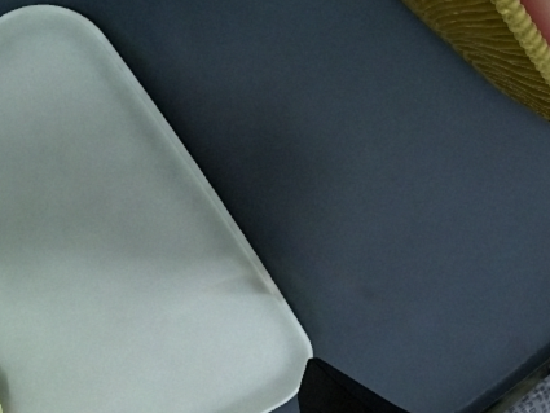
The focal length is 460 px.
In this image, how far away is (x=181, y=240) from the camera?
19.5cm

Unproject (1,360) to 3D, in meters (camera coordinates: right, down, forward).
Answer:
(-0.134, 0.076, 0.189)

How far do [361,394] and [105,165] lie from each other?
0.135m

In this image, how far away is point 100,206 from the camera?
0.182 m

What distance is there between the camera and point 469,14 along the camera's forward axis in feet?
0.473

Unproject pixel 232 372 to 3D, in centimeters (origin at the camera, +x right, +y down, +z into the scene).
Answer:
(-2.0, 8.4, 22.3)

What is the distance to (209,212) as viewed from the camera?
193 mm

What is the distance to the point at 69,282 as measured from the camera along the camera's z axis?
7.37 inches

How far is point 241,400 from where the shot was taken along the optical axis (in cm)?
22.9

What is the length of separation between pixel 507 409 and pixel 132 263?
0.257m

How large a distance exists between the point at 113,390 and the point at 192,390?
4.1cm

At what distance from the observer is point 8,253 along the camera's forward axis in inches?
6.92

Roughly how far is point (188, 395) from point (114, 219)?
10.3cm

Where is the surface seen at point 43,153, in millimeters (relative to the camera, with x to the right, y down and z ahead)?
(-92, -24, 169)

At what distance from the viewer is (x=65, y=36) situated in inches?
6.23

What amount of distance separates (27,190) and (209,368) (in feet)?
0.405

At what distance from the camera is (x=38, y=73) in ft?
0.523

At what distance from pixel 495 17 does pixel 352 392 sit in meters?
0.119
